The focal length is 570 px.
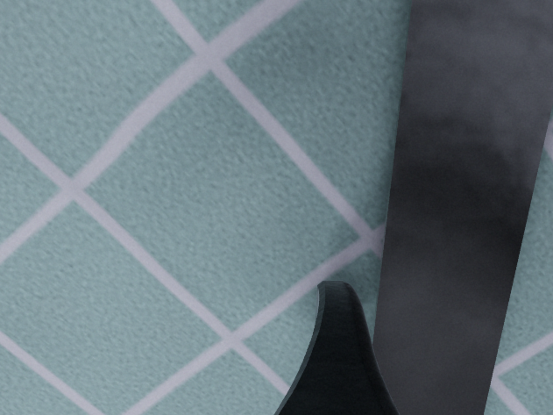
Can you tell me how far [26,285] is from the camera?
12.3cm

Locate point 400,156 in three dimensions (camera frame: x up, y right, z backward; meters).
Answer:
(0.010, 0.024, -0.113)

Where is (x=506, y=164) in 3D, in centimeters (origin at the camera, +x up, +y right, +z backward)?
(0.8, 4.5, -11.5)

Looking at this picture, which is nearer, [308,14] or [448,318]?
[308,14]

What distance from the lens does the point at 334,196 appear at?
0.12 m

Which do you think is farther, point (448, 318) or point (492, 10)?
point (448, 318)

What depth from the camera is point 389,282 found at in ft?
0.41

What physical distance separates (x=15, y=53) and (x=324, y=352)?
7.6 cm

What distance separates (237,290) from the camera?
126mm

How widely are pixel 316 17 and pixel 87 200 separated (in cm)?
5.8

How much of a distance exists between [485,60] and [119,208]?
0.250ft

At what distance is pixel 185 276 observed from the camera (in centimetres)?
12.4

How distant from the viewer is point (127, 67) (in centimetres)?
10.6

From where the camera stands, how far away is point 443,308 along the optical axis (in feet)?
0.42

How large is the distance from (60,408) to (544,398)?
0.387ft

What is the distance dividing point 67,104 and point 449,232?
80 millimetres

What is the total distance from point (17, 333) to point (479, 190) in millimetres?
105

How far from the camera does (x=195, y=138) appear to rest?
11.2cm

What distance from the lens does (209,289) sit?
0.12 meters

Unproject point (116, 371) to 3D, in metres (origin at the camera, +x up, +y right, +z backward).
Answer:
(-0.038, -0.037, -0.133)
